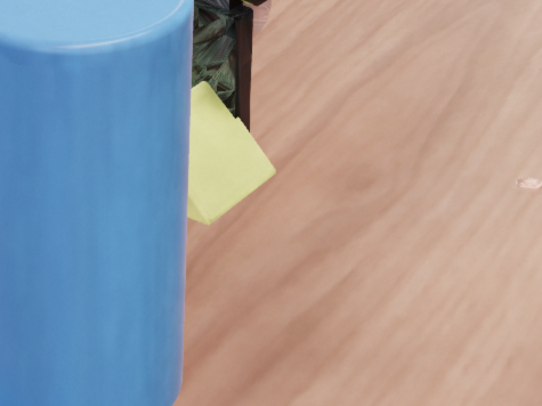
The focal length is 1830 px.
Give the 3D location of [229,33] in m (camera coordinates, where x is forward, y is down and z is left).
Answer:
(0.431, -0.040, 0.010)

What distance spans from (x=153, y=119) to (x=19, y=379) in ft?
0.137

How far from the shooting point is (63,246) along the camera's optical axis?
8.90 inches

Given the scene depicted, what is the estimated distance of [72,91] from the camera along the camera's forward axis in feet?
0.703

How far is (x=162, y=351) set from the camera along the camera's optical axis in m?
0.243

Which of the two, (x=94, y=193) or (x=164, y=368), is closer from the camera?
(x=94, y=193)

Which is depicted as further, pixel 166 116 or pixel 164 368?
pixel 164 368

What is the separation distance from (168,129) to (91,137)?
1.1 centimetres

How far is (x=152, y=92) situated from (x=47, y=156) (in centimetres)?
1.5

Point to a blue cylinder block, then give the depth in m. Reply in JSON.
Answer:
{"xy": [61, 192], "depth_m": 0.222}

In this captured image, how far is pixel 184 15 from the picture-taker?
220 millimetres

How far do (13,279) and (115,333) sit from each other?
1.5 cm

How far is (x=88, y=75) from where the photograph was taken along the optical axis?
0.214 metres

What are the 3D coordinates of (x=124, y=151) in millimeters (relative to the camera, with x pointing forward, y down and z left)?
(221, -6, 18)

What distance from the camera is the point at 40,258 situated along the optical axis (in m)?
0.227

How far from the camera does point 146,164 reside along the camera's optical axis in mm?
224

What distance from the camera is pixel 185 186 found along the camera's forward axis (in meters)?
0.235
